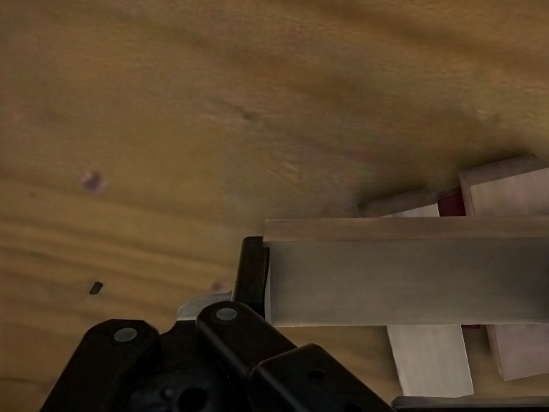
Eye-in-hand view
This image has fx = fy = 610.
Camera-to-point (378, 129) range? I need it in mm.
199
Camera-to-point (26, 43) range? I need it in mm.
193
Camera-to-point (46, 290) range? I need it in mm.
226
Camera-to-point (317, 380) range? I need it in mm.
91
Camera-to-point (121, 6) range? I need it in mm.
188
